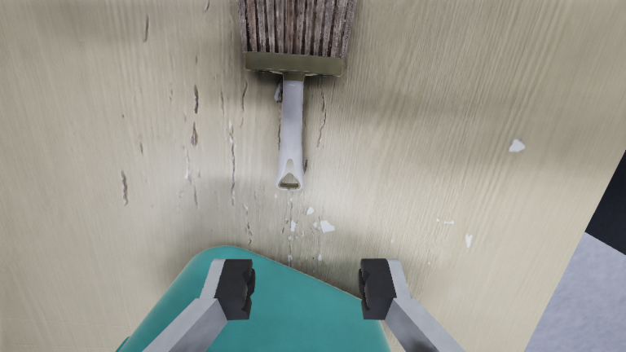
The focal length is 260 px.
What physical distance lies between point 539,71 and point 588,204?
151 millimetres

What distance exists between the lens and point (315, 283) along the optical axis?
269 mm

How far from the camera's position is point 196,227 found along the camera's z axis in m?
0.267

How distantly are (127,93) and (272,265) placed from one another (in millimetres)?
198

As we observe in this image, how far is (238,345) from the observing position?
17.4cm

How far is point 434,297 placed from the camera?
0.997ft

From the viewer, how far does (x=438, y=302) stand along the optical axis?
30.7 cm

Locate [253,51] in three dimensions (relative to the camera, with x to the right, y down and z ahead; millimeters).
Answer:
(-43, -89, 190)

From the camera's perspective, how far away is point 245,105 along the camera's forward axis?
22.5cm

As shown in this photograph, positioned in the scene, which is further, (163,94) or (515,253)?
(515,253)

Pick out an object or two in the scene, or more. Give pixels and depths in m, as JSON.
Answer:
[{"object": "brush", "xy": [295, 44], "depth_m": 0.194}]

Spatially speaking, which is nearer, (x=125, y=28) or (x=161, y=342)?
(x=161, y=342)

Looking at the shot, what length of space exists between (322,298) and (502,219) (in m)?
0.198

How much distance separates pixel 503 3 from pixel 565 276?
158.4cm

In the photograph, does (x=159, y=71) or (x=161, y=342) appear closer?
(x=161, y=342)

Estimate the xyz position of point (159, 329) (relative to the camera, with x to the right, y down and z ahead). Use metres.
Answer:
(-0.098, 0.098, 0.169)

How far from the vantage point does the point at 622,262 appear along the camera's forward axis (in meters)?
1.213

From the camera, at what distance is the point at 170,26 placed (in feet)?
0.667
